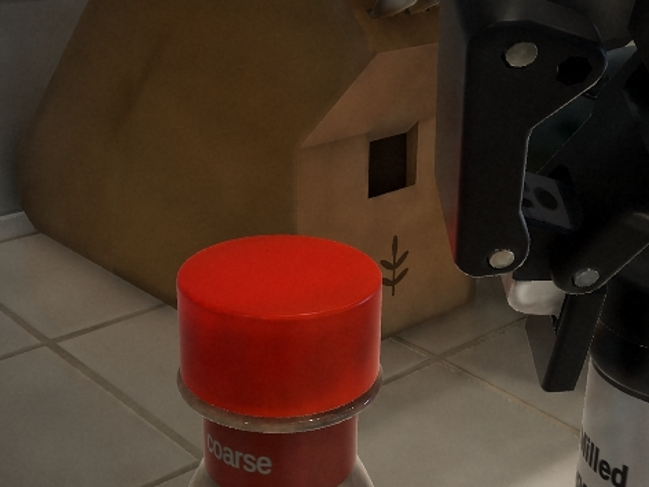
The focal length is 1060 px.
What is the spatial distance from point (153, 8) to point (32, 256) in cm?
15.8

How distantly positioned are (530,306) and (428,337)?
22.7cm

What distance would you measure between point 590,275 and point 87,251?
0.351m

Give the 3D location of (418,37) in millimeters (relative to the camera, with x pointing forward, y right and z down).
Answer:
(348, 31, -68)

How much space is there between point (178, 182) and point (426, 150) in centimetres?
10.3

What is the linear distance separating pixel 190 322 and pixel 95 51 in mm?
276

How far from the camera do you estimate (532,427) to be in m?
0.380

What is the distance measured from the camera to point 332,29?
34.7 centimetres

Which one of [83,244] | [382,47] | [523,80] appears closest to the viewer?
[523,80]

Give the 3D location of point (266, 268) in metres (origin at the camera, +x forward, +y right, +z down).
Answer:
(0.226, -0.012, 0.005)

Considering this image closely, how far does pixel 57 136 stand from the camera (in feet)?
1.667

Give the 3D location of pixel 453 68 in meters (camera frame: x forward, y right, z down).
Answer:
(0.178, 0.022, -0.030)

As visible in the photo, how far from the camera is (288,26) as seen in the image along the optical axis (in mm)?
363

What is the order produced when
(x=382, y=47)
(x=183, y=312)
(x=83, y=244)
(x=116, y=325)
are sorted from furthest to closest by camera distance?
(x=83, y=244), (x=116, y=325), (x=382, y=47), (x=183, y=312)

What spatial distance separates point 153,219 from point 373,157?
0.352 ft

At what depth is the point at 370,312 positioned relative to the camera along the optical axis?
0.711 ft

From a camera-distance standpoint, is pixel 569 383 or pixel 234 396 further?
pixel 569 383

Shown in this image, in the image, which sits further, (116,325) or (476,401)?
(116,325)

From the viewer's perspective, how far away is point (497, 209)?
0.189 m

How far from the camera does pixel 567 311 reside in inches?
8.57

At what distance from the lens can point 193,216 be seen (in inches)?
17.20

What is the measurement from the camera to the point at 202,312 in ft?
0.691

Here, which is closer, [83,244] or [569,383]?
[569,383]
